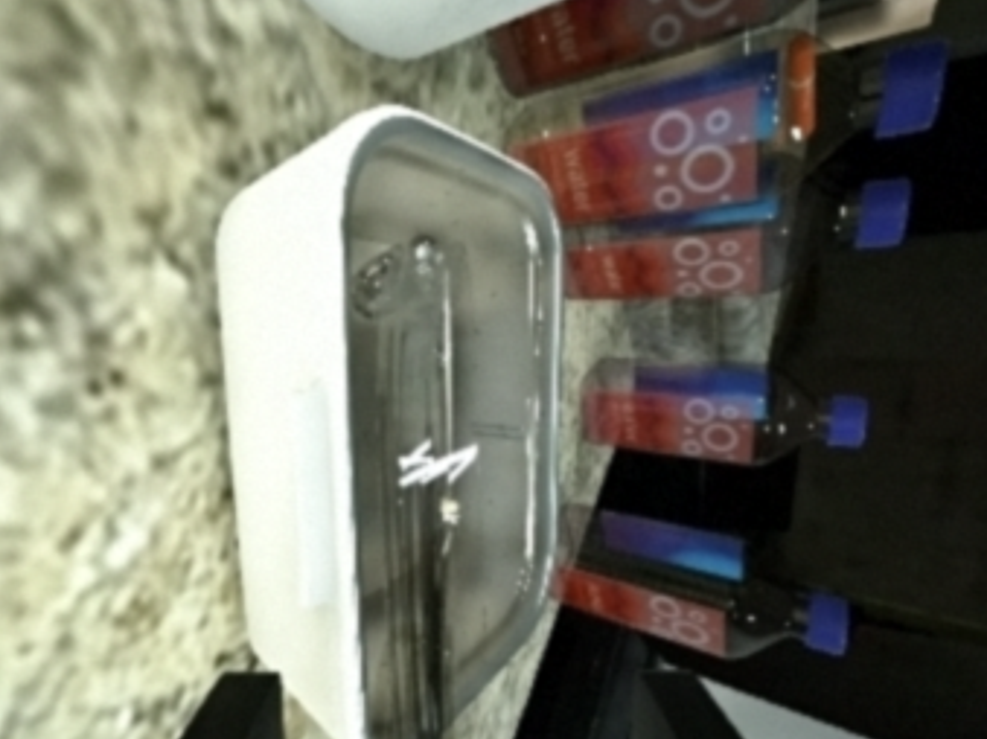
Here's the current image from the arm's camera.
- Up or down, going by the wrist camera, to point the end effector at point x=243, y=178?
= up
- What's the sideways correction so the jaws line up with point x=426, y=109 in centimetres? Digits only. Count right as positive.
= -0.9
- up or down in the picture so the gripper points at point x=426, y=109
= up
- How far must I push the gripper forward so the fingertips line up with point x=426, y=109 in centimetres? Digits only.
= 17.5
- How far forward, along the gripper's axis, is point x=243, y=178 from the tips of the jaws in centimetres? Digits only.
= 10.3
